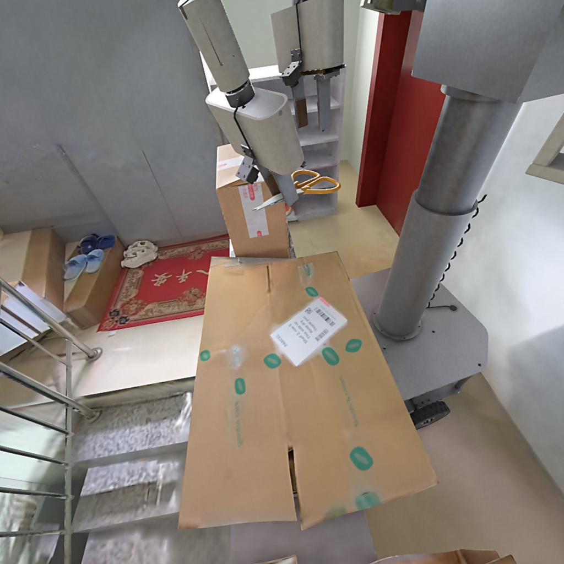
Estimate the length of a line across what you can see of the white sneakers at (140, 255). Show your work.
Physical size ~ 19.7 cm
Edge pixels: (137, 242), (143, 265)
Size in the image = sqrt((143 - 137)**2 + (265 - 242)**2) = 24 px
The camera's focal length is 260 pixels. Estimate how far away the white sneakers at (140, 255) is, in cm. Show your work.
Depth = focal length * physical size / size in the image = 260 * 19.7 / 24 = 213.4 cm
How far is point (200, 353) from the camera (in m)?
0.501
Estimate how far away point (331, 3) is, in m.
0.380
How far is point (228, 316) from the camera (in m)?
0.554
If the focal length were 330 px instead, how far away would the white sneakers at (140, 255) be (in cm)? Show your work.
Depth = focal length * physical size / size in the image = 330 * 19.7 / 24 = 270.9 cm
